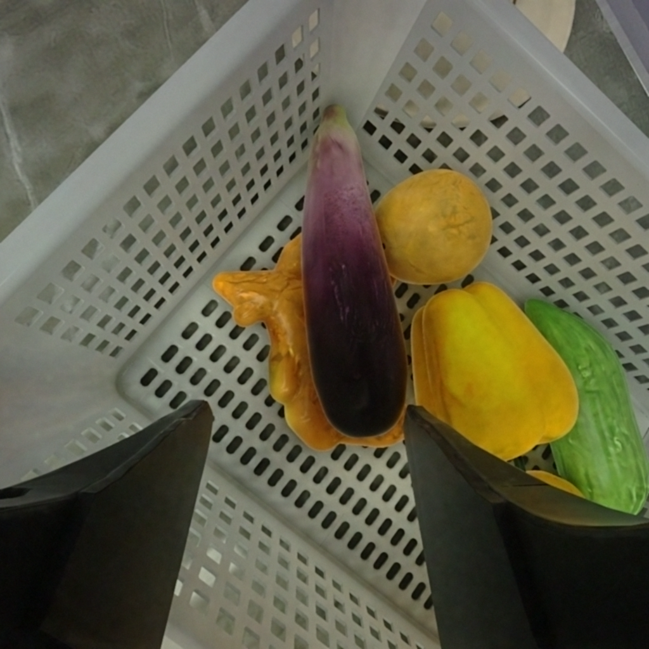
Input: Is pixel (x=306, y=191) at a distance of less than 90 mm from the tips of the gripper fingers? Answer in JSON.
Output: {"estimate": false}
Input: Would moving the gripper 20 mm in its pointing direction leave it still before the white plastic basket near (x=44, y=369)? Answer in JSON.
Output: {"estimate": true}
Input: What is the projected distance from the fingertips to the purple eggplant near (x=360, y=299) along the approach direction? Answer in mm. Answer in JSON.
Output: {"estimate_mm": 66}
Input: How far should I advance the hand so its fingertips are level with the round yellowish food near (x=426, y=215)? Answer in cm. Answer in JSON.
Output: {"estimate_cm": 10.8}
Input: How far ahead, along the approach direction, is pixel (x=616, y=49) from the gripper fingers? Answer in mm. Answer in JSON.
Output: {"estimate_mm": 286}
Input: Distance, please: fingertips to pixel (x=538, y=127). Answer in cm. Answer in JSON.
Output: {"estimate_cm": 16.4}
